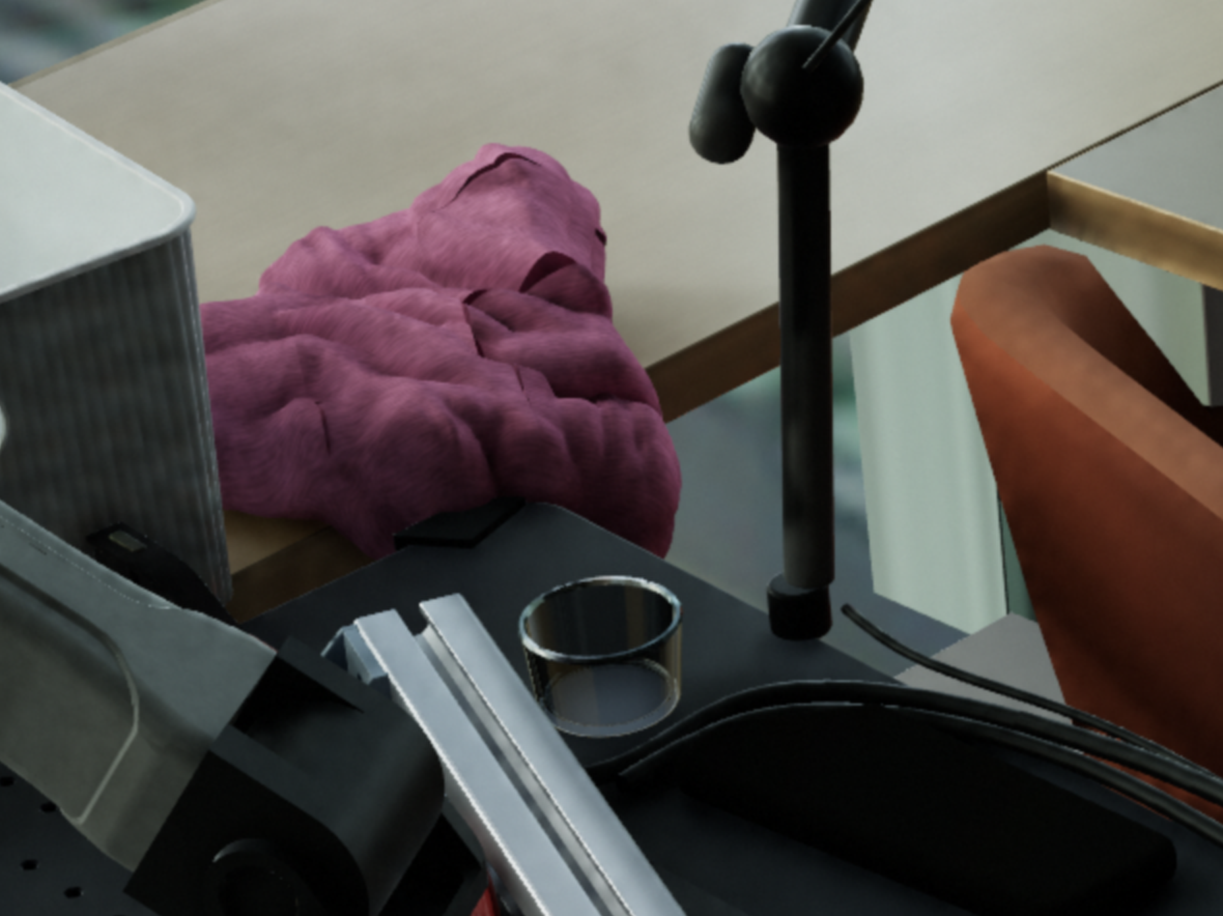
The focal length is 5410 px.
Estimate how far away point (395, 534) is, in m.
1.998
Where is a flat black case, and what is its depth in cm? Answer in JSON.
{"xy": [1007, 849], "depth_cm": 174.4}
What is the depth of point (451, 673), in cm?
182.9
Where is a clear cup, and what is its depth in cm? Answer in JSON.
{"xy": [596, 642], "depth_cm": 189.6}
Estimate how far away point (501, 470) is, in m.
2.017
